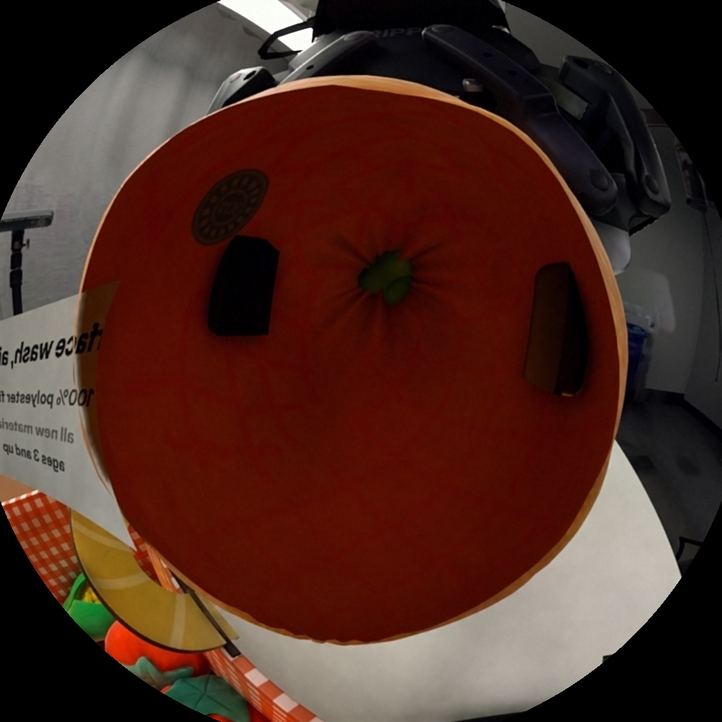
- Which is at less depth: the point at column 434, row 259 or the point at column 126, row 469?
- the point at column 126, row 469
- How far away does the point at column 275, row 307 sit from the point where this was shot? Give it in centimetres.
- 9 cm
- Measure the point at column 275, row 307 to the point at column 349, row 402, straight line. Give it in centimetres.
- 4 cm
